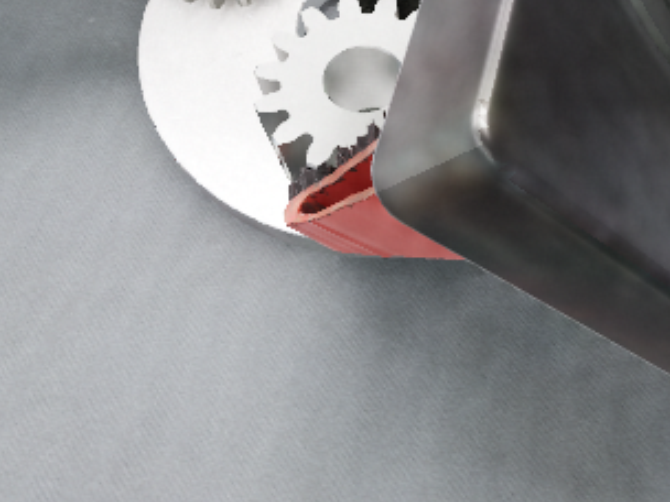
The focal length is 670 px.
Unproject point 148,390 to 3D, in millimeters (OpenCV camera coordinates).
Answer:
(-42, 33, 166)

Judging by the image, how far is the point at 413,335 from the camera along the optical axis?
0.160 m

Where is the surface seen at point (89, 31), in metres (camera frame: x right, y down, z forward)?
(-0.069, -0.063, 0.217)

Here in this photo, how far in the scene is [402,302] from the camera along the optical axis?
0.164 meters

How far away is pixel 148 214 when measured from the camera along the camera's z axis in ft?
0.614

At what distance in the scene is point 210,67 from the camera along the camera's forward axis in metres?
0.195

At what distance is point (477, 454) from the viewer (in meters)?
0.145

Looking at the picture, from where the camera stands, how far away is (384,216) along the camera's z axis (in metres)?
0.098

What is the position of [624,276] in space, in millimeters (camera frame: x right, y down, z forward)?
(24, 2, 52)

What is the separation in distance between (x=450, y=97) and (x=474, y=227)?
10 millimetres

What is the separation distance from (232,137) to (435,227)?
0.137m

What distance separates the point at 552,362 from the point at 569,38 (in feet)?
0.377

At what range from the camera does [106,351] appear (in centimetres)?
17.2

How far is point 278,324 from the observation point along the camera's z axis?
168 millimetres

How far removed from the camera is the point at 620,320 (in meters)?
0.060
